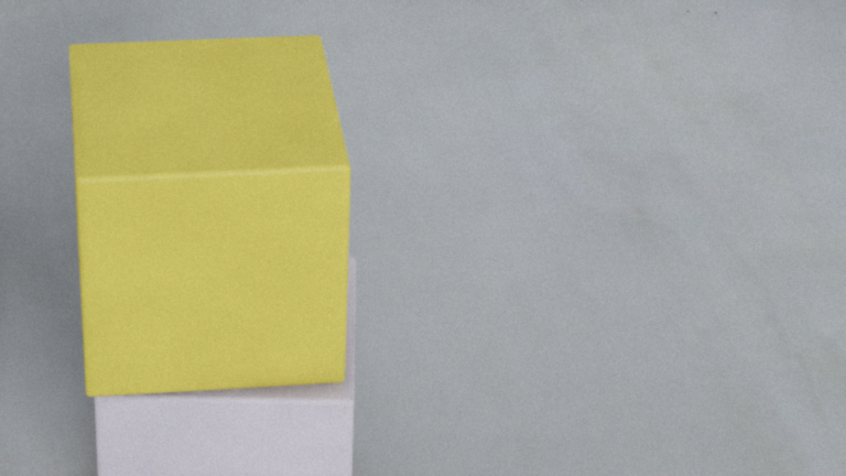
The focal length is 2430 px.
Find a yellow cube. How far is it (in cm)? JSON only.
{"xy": [172, 206], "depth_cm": 53.3}
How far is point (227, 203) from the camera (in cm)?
53.4
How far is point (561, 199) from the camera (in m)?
0.747
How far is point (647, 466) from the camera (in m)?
0.642
